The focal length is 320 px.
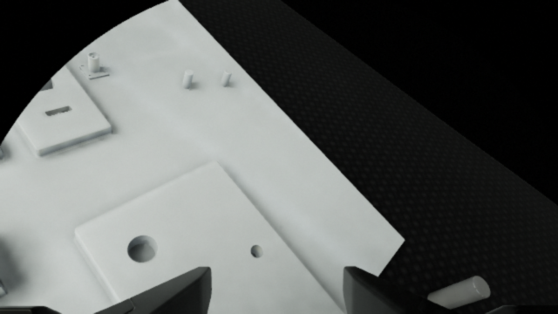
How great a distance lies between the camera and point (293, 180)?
29.2 cm

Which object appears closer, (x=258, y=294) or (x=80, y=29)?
(x=80, y=29)

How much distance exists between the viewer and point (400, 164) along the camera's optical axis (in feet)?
1.25

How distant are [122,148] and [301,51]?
0.28m

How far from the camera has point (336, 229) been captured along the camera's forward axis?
0.28 meters

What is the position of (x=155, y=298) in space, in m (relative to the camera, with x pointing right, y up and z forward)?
(-0.030, -0.034, 0.078)

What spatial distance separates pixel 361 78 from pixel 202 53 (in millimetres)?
232

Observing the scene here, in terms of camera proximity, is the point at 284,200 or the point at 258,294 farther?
the point at 284,200

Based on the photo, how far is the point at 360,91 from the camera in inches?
17.43

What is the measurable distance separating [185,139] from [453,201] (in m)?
0.31

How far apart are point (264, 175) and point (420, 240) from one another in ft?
0.56

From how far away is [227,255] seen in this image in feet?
0.70

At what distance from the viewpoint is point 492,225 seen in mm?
379

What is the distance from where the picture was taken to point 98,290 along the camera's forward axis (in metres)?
0.19

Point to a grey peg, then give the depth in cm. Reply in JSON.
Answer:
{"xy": [469, 290], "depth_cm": 24.6}

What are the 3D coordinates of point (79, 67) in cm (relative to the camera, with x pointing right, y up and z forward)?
(-16.8, 7.5, 27.2)

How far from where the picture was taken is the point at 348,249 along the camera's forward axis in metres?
0.27

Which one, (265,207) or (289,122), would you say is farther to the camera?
(289,122)
